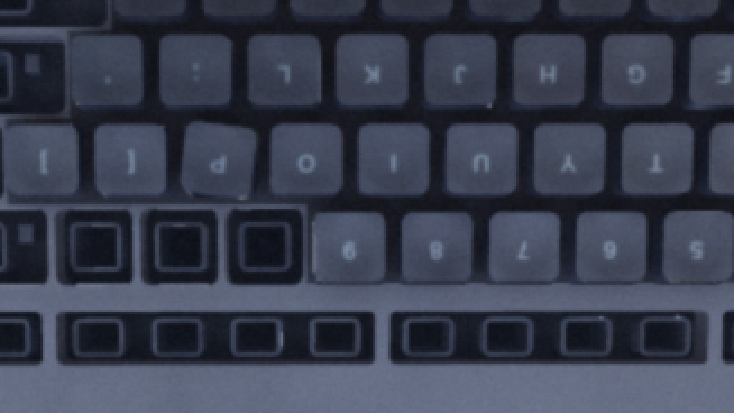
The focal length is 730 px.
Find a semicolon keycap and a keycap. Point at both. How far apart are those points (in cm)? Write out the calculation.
Semicolon keycap: pixel (182, 70), depth ≈ 15.9 cm
Keycap: pixel (595, 254), depth ≈ 16.2 cm
Difference in the image plane ≈ 9.9 cm
Depth difference = 16.2 - 15.9 = 0.3 cm
Distance = √(difference in the image plane² + depth difference²) = √(9.9² + 0.3²) = 9.9 cm
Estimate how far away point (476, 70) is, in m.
0.159
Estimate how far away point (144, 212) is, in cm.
16.6
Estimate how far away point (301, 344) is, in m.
0.173
